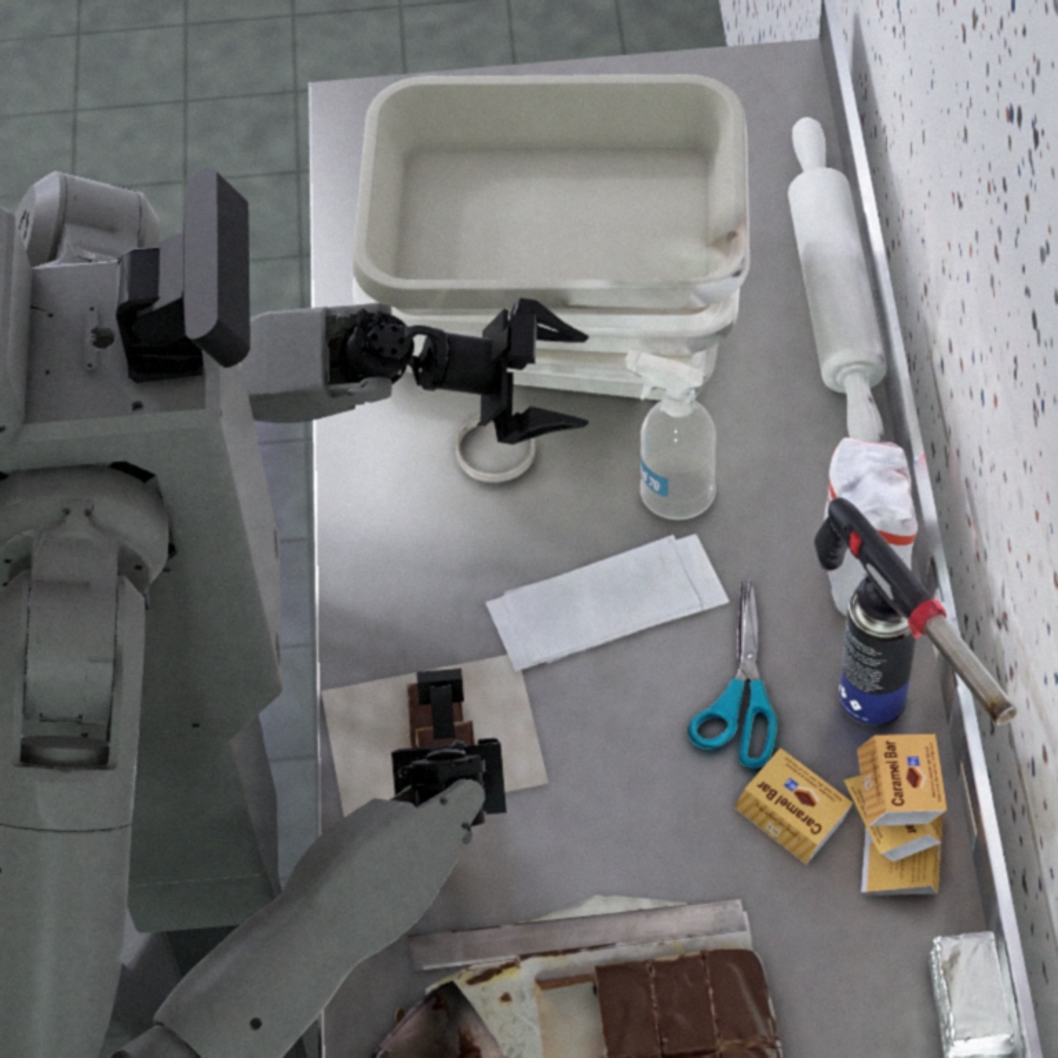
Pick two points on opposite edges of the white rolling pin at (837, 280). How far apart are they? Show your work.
Physical size ≈ 6.9 cm
Edge pixels: (806, 287), (867, 275)
Size in pixels = √((867 - 806)² + (287 - 275)²) = 62 px
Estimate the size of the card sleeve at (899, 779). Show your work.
Physical size ≈ 7.5 cm
Edge pixels: (862, 785), (940, 774)
Size in pixels = √((940 - 862)² + (785 - 774)²) = 79 px
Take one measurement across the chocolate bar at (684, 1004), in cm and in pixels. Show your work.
Physical size ≈ 5.1 cm
Edge pixels: (655, 1008), (710, 1001)
Size in pixels = √((710 - 655)² + (1008 - 1001)²) = 55 px
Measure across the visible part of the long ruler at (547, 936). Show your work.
Physical size ≈ 32.1 cm
Edge pixels: (410, 953), (743, 912)
Size in pixels = √((743 - 410)² + (953 - 912)²) = 336 px
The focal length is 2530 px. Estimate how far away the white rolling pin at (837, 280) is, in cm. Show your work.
Distance from the camera = focal length · physical size / size in pixels = 2530 · 6.9 / 62 = 281.6 cm
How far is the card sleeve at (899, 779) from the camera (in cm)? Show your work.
Distance from the camera = focal length · physical size / size in pixels = 2530 · 7.5 / 79 = 240.2 cm
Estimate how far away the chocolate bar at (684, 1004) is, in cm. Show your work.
Distance from the camera = focal length · physical size / size in pixels = 2530 · 5.1 / 55 = 234.6 cm
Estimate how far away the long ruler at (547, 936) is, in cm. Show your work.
Distance from the camera = focal length · physical size / size in pixels = 2530 · 32.1 / 336 = 241.7 cm
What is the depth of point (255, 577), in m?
2.196
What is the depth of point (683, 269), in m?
2.698
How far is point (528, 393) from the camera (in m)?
2.808
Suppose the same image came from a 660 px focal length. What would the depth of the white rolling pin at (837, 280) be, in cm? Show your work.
Distance from the camera = focal length · physical size / size in pixels = 660 · 6.9 / 62 = 73.5 cm
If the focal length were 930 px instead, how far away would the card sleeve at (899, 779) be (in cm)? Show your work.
Distance from the camera = focal length · physical size / size in pixels = 930 · 7.5 / 79 = 88.3 cm
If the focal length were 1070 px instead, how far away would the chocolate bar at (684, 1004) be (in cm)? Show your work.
Distance from the camera = focal length · physical size / size in pixels = 1070 · 5.1 / 55 = 99.2 cm
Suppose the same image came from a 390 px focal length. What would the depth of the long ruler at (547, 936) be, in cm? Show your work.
Distance from the camera = focal length · physical size / size in pixels = 390 · 32.1 / 336 = 37.3 cm
